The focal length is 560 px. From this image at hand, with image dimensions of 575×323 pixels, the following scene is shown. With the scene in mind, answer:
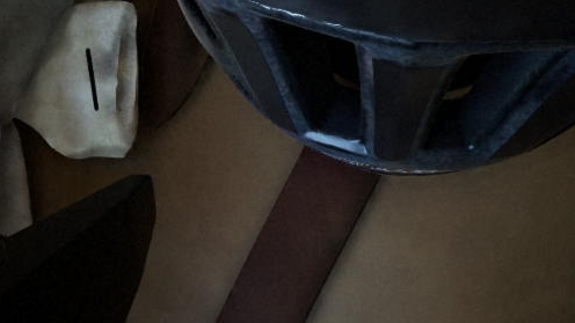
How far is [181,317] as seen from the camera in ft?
0.984

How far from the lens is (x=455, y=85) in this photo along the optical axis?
0.247 meters

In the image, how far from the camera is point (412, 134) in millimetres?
188

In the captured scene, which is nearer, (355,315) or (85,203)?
(85,203)

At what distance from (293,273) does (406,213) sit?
0.063m

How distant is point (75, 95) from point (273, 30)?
176 millimetres

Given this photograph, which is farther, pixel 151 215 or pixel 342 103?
pixel 342 103

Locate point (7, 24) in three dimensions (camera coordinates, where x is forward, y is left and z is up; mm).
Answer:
(300, 151, 74)

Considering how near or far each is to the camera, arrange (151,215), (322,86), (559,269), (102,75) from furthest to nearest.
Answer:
(102,75) > (559,269) > (322,86) > (151,215)

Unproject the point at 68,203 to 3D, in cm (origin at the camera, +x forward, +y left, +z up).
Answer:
(32.3, 12.6, -2.4)

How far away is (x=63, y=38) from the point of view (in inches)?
12.11

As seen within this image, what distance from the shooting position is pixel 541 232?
0.258m

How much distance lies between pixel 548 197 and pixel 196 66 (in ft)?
0.616

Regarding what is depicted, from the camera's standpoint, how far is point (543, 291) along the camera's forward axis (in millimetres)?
258

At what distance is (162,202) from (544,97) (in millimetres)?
202

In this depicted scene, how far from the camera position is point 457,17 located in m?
0.127

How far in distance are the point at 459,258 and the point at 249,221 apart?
0.345ft

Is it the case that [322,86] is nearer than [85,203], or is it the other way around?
[85,203]

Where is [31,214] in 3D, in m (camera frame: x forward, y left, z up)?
(0.333, 0.152, -0.032)

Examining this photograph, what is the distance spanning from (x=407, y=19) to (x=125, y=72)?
0.663 feet

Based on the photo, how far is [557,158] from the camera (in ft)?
0.850

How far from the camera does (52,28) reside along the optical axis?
311 millimetres

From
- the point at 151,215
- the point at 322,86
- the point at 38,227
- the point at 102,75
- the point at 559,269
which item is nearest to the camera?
the point at 38,227
